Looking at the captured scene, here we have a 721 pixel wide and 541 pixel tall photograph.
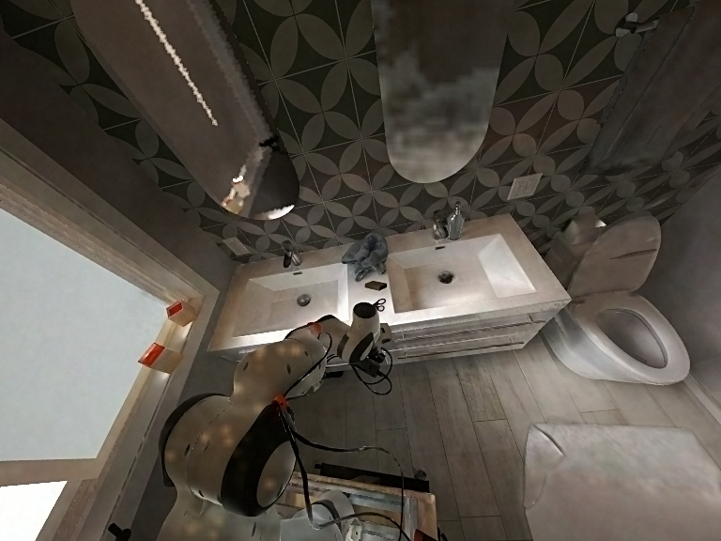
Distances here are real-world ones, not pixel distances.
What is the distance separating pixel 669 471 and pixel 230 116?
244.2cm

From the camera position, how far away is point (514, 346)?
124.0cm

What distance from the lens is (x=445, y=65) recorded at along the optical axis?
0.69 m

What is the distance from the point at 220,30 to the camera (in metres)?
0.60

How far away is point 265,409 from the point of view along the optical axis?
0.33 meters

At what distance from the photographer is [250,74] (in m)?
0.68

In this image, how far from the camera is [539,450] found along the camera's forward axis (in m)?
1.25

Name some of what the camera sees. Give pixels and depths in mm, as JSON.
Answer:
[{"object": "grey blue cloth", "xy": [366, 254], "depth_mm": 1059}, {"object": "bathroom furniture", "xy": [403, 340], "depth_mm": 998}]

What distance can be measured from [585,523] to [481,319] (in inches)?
44.32

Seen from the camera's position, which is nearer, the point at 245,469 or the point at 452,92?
the point at 245,469

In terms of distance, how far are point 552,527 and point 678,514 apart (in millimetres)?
539

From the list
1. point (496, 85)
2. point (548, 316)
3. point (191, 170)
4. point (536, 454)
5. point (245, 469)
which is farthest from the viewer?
point (536, 454)

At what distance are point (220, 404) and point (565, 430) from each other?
69.72 inches

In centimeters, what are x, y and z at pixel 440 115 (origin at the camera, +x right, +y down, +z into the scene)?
(27.3, -52.8, 78.9)

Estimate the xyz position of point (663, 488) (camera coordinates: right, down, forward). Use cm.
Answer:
(142.6, 102.8, 109.3)

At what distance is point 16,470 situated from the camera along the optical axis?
54.6cm

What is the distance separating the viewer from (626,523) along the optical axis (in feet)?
3.46
